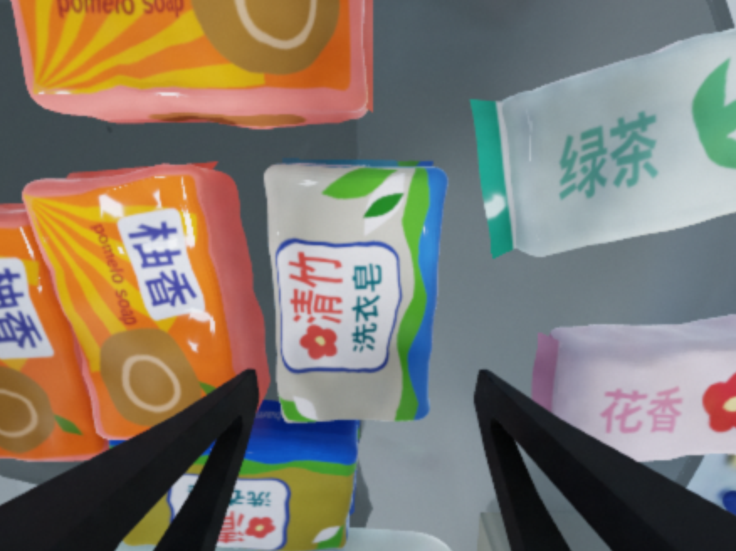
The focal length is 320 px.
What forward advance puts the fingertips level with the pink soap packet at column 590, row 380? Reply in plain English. That'd be 0.021 m.
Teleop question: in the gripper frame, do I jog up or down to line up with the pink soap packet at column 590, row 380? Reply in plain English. Shift down.
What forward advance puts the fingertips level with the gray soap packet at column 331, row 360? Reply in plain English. That'd be 0.017 m.
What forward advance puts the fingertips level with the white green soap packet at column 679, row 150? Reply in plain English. That'd be 0.032 m.
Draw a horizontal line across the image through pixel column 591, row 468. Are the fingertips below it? No.
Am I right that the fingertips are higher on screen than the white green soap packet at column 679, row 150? No.
